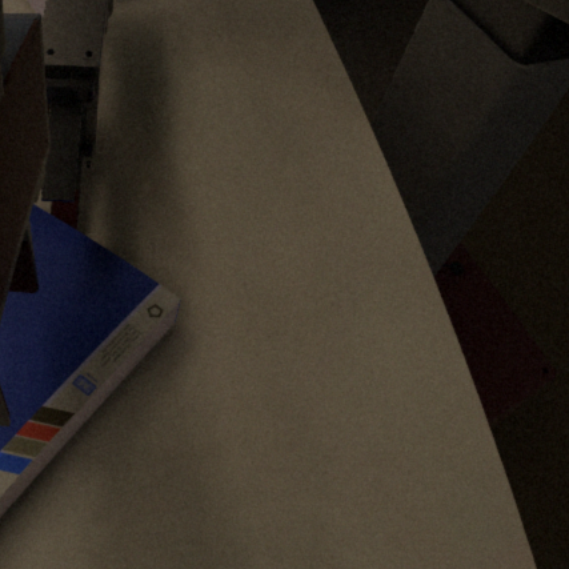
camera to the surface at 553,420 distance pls 148.9 centimetres.
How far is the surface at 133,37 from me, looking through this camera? 70.9 centimetres.
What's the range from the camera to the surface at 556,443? 145.6 centimetres.
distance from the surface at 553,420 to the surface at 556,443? 5.7 centimetres.
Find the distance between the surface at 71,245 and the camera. 50.3 centimetres.
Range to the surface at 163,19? 74.0 centimetres.
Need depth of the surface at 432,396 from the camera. 55.0 centimetres.
